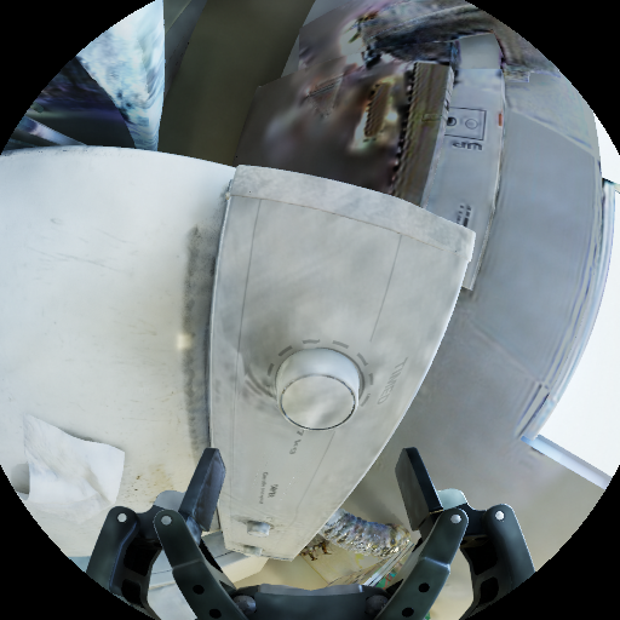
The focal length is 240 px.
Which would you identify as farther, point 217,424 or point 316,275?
point 217,424

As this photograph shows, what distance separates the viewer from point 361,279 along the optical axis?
0.146 meters

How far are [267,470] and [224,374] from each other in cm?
12.8

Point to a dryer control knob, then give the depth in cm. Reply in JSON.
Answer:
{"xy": [316, 378], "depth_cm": 14.1}

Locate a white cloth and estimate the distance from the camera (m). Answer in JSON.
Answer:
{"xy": [87, 464], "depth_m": 0.143}

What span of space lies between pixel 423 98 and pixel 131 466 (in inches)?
30.01

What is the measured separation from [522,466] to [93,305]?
678 mm

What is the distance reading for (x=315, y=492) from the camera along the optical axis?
8.85 inches

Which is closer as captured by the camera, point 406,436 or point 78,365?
point 78,365

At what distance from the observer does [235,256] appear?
0.145 m

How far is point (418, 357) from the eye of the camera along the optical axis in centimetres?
16.2

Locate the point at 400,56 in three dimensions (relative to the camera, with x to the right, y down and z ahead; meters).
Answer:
(0.207, -0.583, 0.293)

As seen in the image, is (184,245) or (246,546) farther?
(246,546)

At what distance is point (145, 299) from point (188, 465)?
10.17 inches

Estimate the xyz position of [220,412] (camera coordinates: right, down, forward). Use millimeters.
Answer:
(-78, 90, 187)

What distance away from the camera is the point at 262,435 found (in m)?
0.193

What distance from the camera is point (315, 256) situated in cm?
14.3

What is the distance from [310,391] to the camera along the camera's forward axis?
0.144 meters

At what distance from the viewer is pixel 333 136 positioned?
47.3 cm
